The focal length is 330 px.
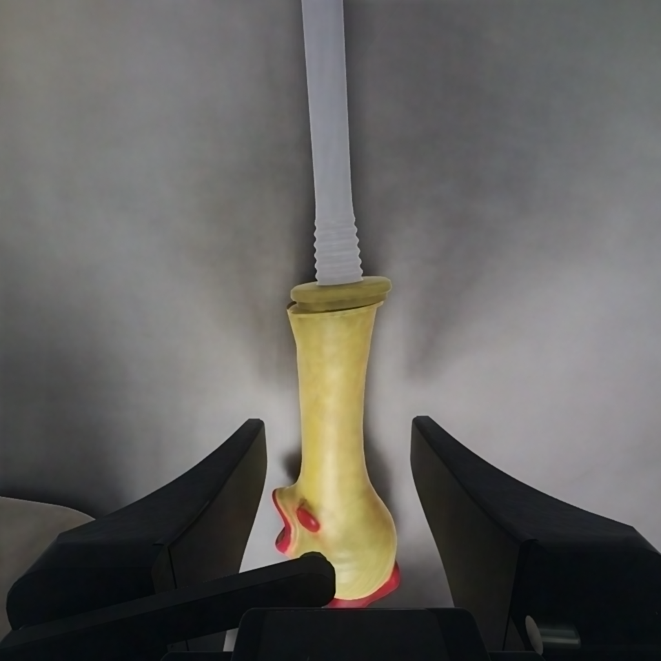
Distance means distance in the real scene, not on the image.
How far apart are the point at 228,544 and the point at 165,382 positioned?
0.279 ft

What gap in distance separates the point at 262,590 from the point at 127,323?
0.129m

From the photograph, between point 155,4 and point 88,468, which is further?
point 88,468

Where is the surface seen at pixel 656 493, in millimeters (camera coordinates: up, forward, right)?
(-82, 163, 163)

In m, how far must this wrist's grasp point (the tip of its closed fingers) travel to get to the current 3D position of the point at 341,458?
0.007

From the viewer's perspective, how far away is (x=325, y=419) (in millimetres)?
120

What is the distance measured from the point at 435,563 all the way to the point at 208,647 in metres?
0.146

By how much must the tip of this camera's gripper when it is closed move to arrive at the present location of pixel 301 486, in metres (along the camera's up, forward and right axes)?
(-0.024, 0.014, -0.015)

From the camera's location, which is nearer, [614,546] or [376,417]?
[614,546]

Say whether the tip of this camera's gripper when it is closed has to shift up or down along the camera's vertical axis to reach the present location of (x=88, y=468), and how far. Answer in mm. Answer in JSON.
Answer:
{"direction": "down", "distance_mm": 25}

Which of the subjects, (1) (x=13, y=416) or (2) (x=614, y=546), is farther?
(1) (x=13, y=416)

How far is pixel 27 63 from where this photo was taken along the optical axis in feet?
0.370

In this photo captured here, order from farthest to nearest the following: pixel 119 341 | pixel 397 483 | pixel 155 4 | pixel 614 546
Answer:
pixel 397 483 → pixel 119 341 → pixel 155 4 → pixel 614 546

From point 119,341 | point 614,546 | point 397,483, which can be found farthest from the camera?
point 397,483

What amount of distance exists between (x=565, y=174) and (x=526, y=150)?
18mm

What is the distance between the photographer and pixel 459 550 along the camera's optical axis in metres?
0.079

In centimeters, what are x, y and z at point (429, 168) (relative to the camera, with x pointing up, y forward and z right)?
(6.1, 12.2, 3.7)

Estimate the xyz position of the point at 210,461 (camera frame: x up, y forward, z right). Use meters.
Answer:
(-0.036, 0.090, -0.033)

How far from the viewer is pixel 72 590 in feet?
0.162

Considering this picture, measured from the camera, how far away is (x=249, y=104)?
4.58 inches

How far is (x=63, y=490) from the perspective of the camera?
16.2 cm

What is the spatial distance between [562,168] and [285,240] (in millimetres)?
108

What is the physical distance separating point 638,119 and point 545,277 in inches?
2.43

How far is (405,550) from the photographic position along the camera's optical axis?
0.173 m

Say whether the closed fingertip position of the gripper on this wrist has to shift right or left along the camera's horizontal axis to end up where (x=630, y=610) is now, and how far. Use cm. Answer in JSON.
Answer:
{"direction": "right", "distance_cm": 4.6}

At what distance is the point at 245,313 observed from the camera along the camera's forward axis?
13.7cm

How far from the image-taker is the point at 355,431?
0.407ft
